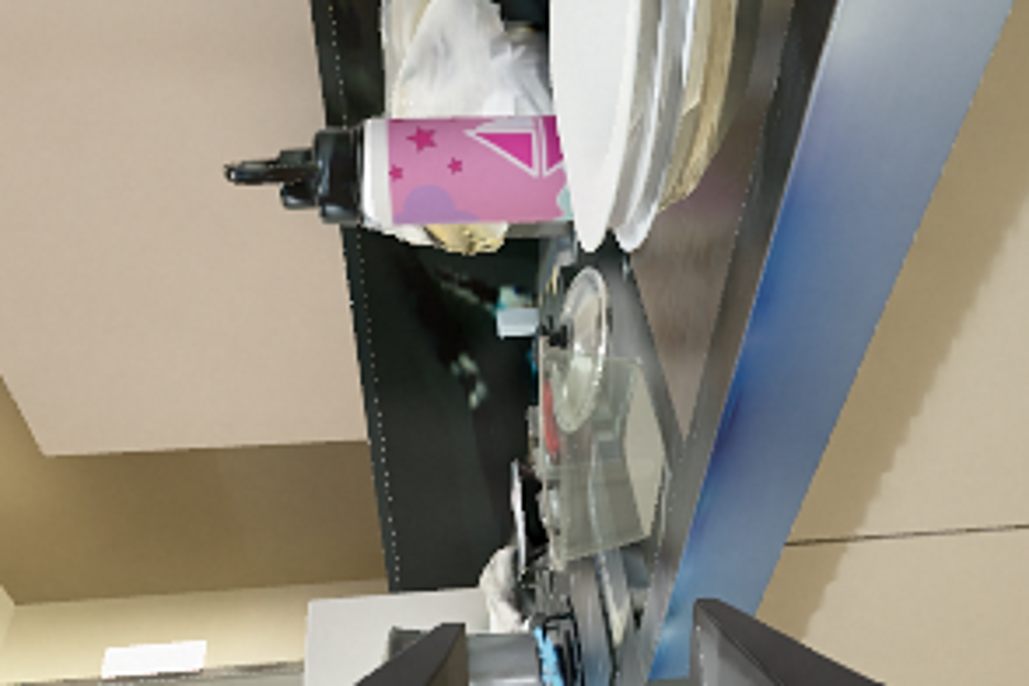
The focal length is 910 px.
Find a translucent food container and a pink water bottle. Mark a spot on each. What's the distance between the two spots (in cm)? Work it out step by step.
Translucent food container: at (586, 509), depth ≈ 64.1 cm
Pink water bottle: at (495, 169), depth ≈ 59.1 cm
Difference across the image ≈ 23.3 cm
Depth difference = 64.1 - 59.1 = 5.0 cm
Total distance = sqrt(difference across the image^2 + depth difference^2) = sqrt(23.3^2 + 5.0^2) = 23.8 cm
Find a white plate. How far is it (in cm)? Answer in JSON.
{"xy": [610, 61], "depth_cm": 52.2}
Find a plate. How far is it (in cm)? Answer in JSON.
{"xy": [743, 50], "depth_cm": 40.1}
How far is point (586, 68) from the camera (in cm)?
53.6
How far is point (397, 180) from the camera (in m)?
0.585
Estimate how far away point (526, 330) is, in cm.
118.5
